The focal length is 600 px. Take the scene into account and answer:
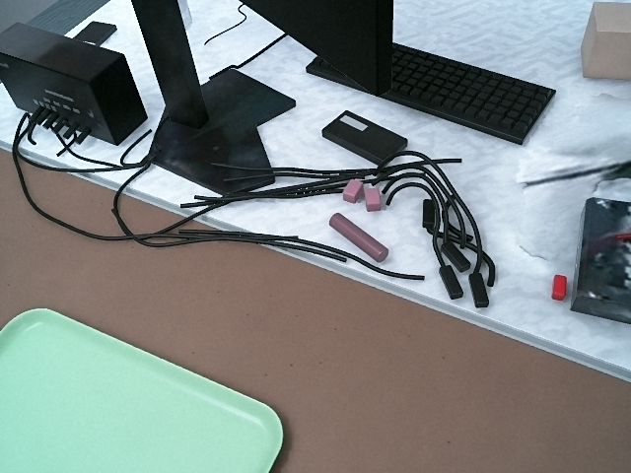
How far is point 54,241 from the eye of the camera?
83.6cm

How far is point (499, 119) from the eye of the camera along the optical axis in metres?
0.893

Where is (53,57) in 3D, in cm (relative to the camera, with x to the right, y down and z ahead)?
(-39.6, -27.0, 90.8)

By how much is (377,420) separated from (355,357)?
78 millimetres

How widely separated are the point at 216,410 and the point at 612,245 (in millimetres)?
495

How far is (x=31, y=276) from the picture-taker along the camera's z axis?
799 millimetres

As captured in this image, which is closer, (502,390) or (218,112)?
(502,390)

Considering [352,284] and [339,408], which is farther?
[352,284]

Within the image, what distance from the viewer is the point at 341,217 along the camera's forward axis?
2.599 feet

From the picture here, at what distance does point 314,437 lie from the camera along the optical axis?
62.8 centimetres

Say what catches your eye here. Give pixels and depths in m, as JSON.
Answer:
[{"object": "flat black box", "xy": [359, 140], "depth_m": 0.893}, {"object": "cable plug", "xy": [453, 288], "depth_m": 0.718}, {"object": "keyboard", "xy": [480, 99], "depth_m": 0.929}, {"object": "monitor", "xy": [197, 126], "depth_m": 0.944}]

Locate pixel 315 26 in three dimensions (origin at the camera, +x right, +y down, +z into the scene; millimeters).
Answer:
(-1, -300, 857)

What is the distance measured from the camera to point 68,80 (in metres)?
0.886

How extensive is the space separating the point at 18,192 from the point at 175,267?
0.308m

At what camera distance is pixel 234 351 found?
0.701m

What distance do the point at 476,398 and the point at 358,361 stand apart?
133 millimetres

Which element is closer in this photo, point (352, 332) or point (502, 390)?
point (502, 390)

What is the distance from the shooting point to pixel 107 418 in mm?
657
